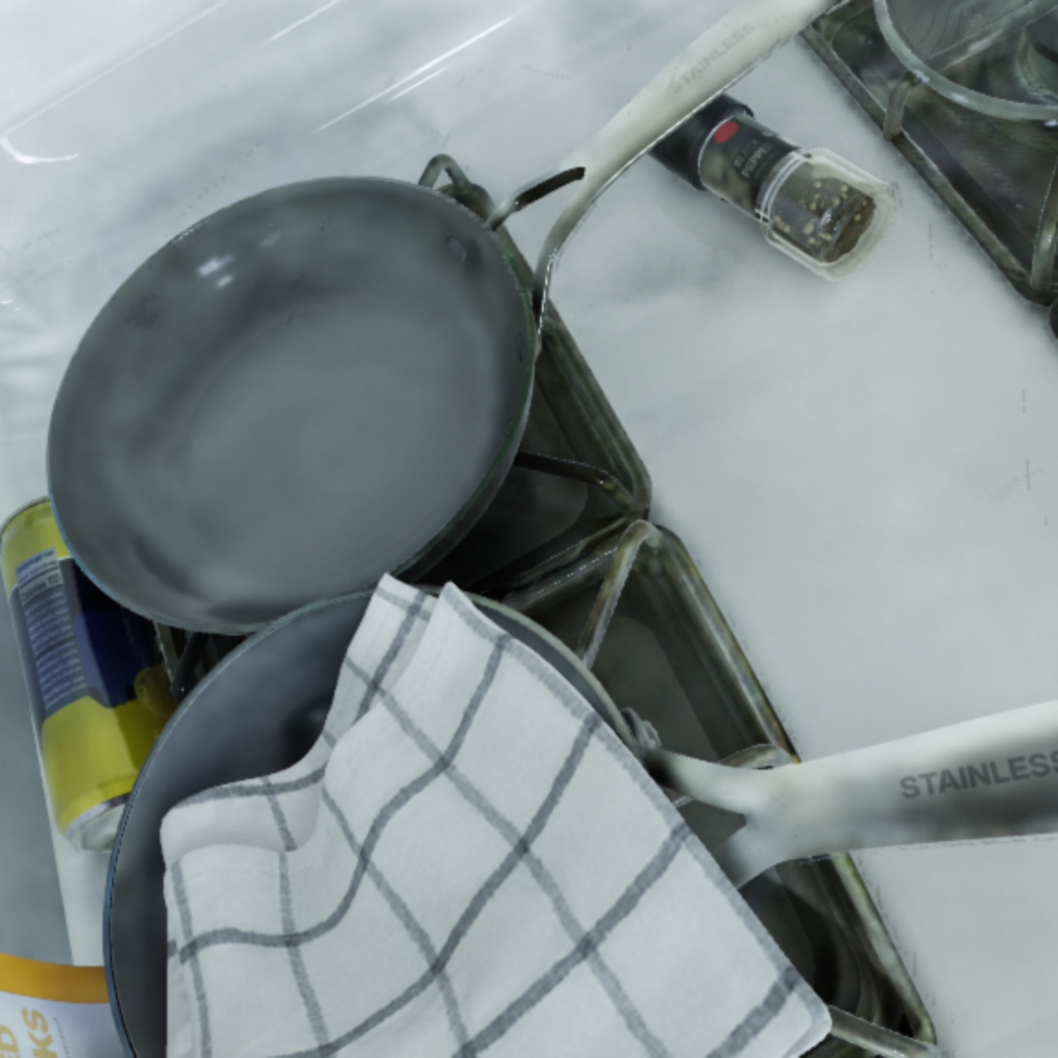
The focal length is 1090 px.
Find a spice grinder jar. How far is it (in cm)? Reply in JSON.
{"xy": [805, 186], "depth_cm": 44.3}
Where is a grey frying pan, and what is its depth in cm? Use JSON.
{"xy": [195, 403], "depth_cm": 48.7}
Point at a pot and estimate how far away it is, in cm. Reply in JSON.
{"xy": [1014, 768], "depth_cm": 24.2}
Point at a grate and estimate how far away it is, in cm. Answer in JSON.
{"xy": [882, 118], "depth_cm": 48.9}
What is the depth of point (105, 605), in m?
0.458
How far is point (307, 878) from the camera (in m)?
0.327
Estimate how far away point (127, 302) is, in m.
0.474
